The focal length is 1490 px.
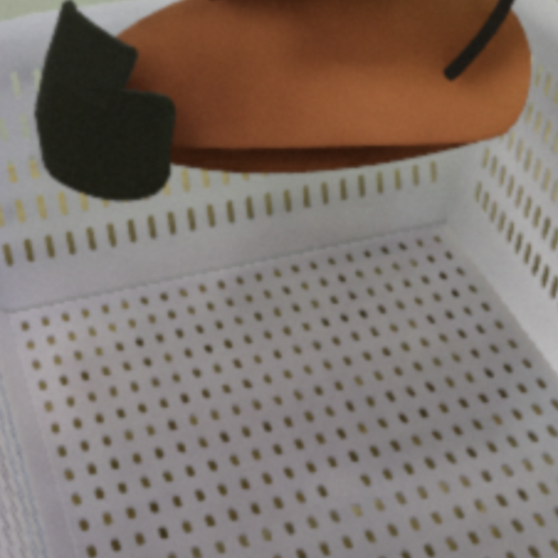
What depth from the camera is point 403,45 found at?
0.447 m

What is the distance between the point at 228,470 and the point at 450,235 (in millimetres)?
159

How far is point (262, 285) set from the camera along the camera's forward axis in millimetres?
583

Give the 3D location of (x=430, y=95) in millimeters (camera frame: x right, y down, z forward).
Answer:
(45, -54, 437)

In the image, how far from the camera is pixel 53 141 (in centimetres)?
45.5

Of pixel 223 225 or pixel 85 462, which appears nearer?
pixel 85 462

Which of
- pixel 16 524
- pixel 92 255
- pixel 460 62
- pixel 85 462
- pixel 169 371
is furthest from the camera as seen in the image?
pixel 92 255

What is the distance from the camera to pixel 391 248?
60.1 centimetres

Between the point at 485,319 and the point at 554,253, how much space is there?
3.8 cm

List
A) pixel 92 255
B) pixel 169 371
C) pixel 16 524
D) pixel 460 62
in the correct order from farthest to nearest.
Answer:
pixel 92 255
pixel 169 371
pixel 460 62
pixel 16 524

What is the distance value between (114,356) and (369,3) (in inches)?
6.66

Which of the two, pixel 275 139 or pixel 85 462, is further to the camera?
pixel 85 462

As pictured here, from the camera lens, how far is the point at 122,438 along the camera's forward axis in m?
0.515

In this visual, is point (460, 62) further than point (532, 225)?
No

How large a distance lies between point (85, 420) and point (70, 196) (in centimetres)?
9.3

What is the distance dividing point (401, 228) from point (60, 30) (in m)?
0.197

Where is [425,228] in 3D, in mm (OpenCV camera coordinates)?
(60, -21, 611)

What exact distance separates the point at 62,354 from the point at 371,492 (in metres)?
0.132

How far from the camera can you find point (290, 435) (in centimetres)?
51.4

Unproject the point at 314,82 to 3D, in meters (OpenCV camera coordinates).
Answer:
(0.010, -0.058, 0.435)

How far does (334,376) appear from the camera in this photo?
0.538 m

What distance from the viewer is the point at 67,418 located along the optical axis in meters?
0.524

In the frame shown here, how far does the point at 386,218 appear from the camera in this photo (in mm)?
610
